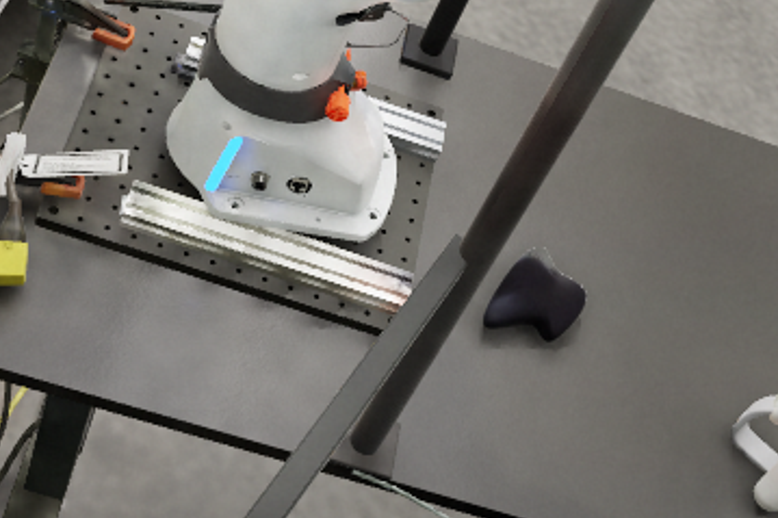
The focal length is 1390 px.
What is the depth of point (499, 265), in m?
1.383
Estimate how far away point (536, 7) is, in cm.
290.5
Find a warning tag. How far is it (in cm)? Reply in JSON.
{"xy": [74, 165], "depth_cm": 122.1}
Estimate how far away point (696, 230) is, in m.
1.495
